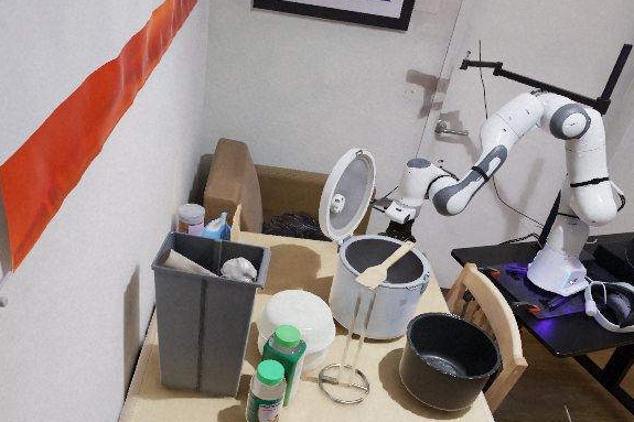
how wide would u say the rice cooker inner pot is approx. 0.7 ft
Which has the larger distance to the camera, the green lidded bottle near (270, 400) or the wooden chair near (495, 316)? the wooden chair
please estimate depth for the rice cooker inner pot approx. 4.9 ft
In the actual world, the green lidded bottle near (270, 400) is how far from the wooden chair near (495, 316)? approx. 2.6 ft
